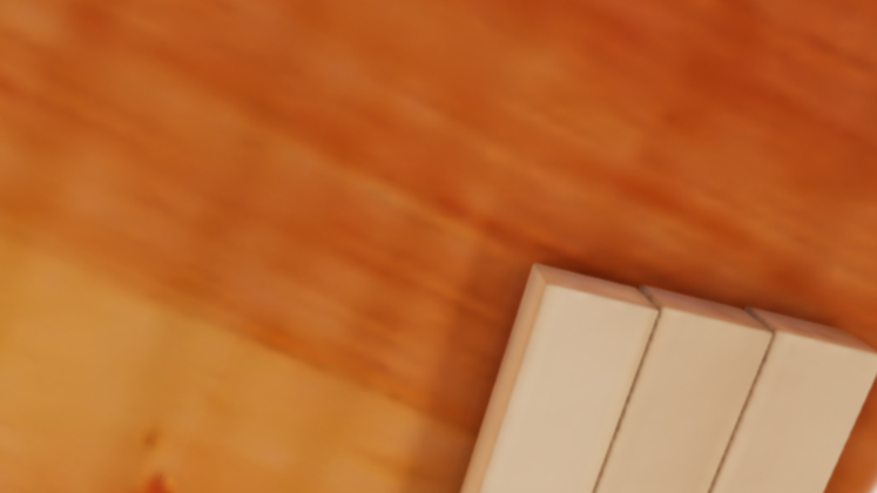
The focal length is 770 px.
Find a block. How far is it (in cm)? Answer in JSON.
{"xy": [559, 409], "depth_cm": 16.1}
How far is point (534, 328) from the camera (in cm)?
15.7
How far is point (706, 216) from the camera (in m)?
0.166
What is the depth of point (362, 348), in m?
0.174
